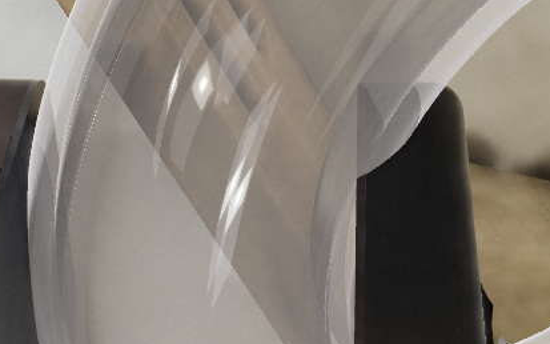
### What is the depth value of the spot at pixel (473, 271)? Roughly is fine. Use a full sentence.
The range from the camera to the spot at pixel (473, 271) is 0.08 meters.

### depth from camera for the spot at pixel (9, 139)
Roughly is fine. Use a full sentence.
The distance from the camera to the spot at pixel (9, 139) is 0.09 meters.

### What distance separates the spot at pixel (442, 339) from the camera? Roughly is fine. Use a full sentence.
The distance from the camera to the spot at pixel (442, 339) is 0.08 meters.

